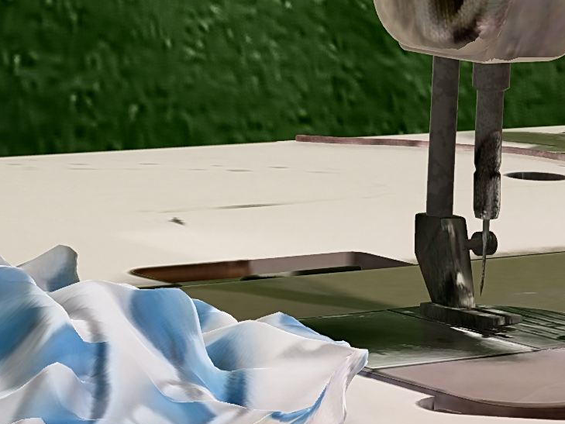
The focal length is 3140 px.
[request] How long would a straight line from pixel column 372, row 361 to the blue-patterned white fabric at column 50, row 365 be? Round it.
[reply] 14 cm
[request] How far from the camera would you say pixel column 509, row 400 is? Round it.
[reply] 74 cm
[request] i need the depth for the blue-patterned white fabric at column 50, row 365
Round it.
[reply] 66 cm
